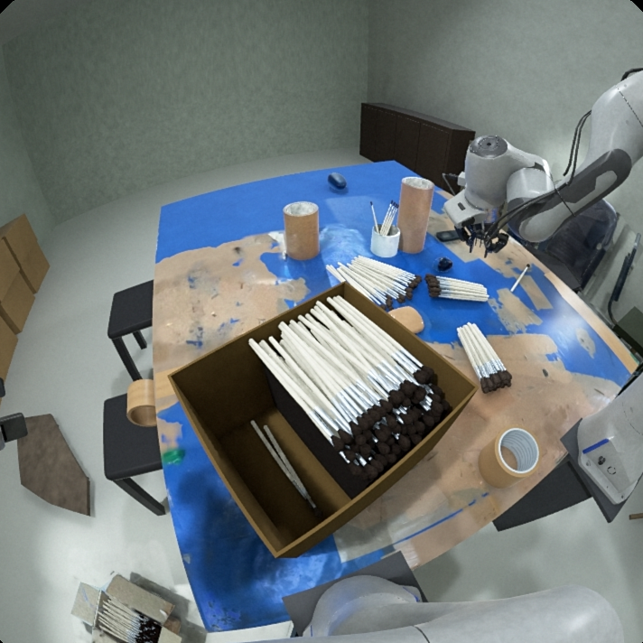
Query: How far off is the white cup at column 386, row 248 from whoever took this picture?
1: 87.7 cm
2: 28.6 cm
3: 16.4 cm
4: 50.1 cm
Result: 1: 87.7 cm
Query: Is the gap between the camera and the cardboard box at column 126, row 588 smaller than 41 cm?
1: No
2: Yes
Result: 1: No
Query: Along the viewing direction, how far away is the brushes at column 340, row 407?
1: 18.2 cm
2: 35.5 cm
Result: 2: 35.5 cm
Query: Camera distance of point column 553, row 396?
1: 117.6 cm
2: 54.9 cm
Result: 2: 54.9 cm
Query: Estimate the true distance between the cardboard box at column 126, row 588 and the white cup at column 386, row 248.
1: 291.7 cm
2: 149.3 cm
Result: 2: 149.3 cm
